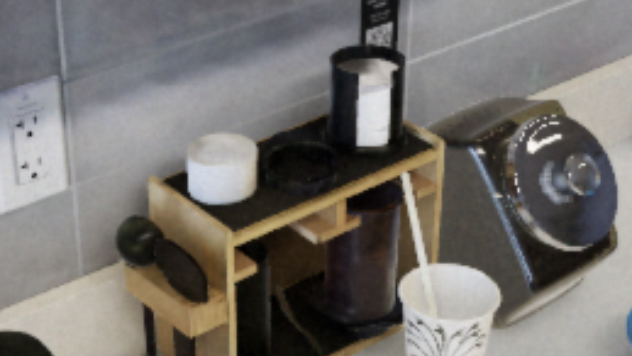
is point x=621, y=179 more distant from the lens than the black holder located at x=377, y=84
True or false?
True

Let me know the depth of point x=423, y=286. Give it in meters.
It's about 1.24 metres away.

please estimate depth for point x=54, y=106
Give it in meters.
Approximately 1.12 metres.

